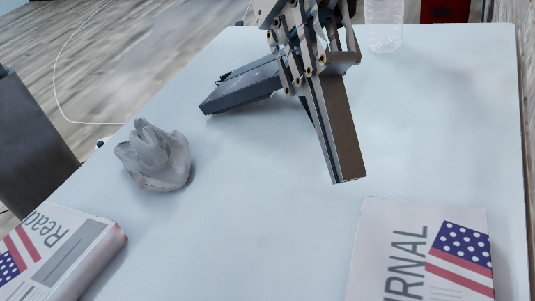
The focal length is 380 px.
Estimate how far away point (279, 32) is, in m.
0.31
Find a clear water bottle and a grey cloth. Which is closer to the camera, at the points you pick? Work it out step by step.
Clear water bottle: pixel (377, 12), depth ≈ 63.4 cm
Grey cloth: pixel (147, 166), depth ≈ 51.9 cm
Depths: 51.9 < 63.4
Closer: grey cloth
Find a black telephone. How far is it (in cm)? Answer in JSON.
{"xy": [233, 97], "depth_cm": 57.2}
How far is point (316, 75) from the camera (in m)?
0.28
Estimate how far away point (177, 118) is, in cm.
66.1
